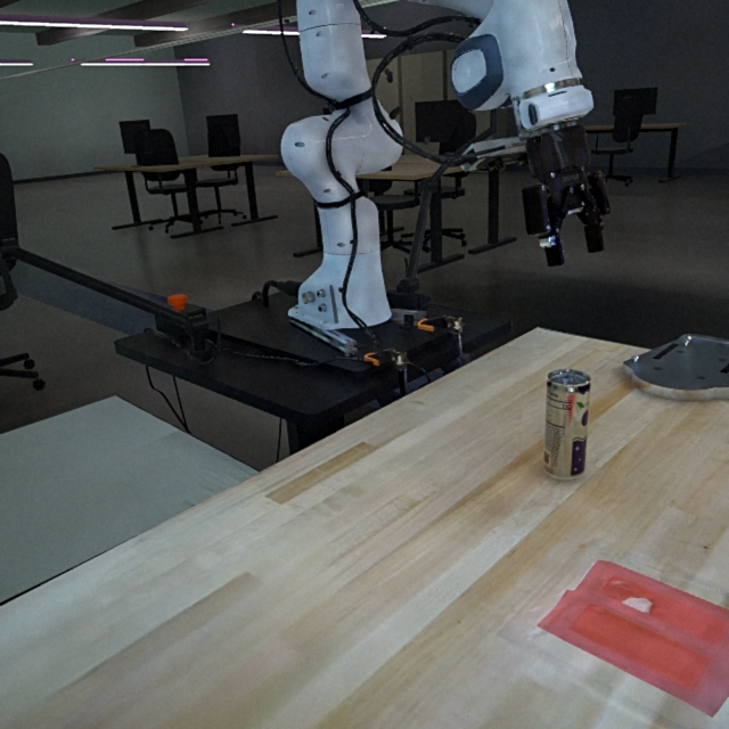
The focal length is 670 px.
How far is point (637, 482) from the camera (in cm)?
84.6
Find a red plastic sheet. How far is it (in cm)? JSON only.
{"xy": [621, 638], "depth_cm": 60.3}
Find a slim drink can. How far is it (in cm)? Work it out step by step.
Location: (560, 429)
Edge pixels: (562, 479), (569, 369)
Size in the image = √((569 - 562)² + (479 - 369)²) = 110 px
Actual size ≈ 14.1 cm
Depth = focal length × actual size / size in the image = 670 × 14.1 / 110 = 85.9 cm
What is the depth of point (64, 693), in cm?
58.6
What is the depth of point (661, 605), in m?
0.639
